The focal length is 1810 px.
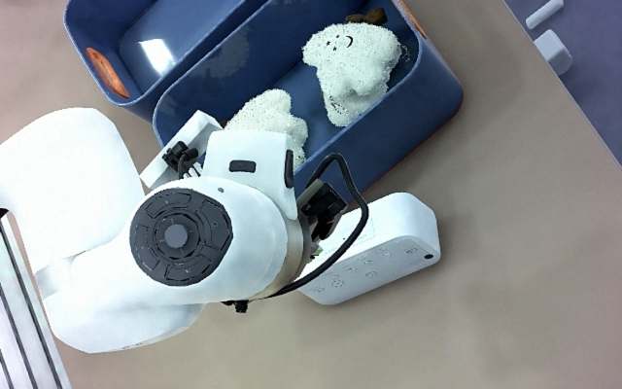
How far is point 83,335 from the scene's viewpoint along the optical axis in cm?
129.7

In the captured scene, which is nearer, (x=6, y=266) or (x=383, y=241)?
(x=383, y=241)

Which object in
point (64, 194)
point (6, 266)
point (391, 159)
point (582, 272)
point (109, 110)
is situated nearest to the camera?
point (64, 194)

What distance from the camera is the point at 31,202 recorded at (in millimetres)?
1303

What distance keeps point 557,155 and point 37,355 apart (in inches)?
29.58

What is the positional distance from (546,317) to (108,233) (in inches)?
18.44

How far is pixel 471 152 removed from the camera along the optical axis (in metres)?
1.71

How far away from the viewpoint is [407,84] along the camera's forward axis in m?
1.67

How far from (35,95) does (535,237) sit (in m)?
0.71

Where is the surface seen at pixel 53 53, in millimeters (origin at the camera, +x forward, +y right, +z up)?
(2102, -299, 163)

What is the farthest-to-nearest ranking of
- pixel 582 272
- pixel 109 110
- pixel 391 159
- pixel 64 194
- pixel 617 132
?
pixel 617 132 > pixel 109 110 > pixel 391 159 > pixel 582 272 > pixel 64 194

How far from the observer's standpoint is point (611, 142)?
2.72 meters

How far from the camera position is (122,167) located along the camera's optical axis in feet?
4.33

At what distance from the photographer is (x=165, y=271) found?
123.9 centimetres

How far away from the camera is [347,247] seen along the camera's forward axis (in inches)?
54.39

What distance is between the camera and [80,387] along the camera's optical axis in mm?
1864

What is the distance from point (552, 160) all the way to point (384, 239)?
0.17 meters

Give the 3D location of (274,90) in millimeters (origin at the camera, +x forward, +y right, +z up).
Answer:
(1784, -36, 102)

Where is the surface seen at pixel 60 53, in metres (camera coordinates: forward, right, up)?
(2.095, -0.290, 0.163)

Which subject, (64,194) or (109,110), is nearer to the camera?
(64,194)

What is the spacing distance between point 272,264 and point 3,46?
0.92 metres

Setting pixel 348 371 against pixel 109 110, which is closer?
pixel 348 371

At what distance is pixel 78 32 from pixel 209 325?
0.38 metres
